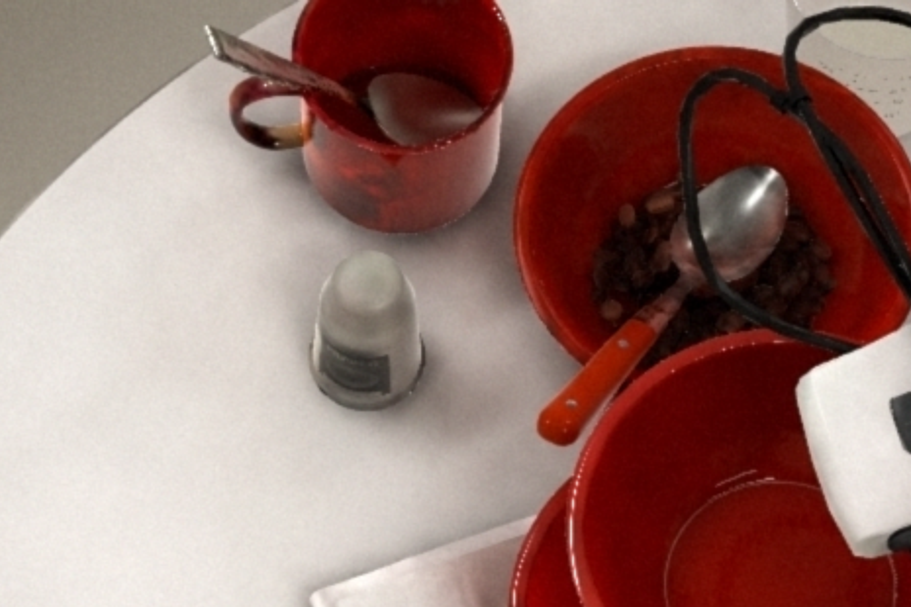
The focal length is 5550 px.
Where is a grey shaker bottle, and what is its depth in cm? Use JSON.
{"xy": [355, 306], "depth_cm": 213.7}
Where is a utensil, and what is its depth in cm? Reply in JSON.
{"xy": [416, 106], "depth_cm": 223.1}
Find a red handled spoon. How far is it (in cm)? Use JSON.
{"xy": [576, 414], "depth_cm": 210.0}
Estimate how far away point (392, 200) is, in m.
2.20
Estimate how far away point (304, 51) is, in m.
2.18
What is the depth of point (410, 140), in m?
2.22
